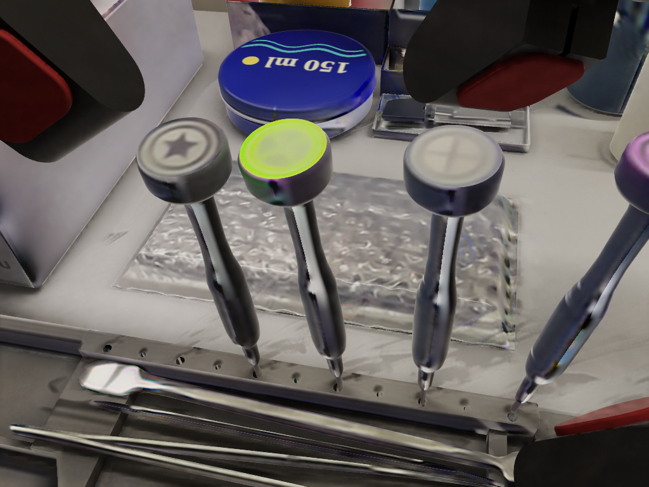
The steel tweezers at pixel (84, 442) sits 18.8 cm from the camera.
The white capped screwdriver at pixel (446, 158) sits 10.9 cm from the camera.
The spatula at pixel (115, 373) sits 21.1 cm from the camera.
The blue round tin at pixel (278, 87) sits 31.8 cm from the camera.
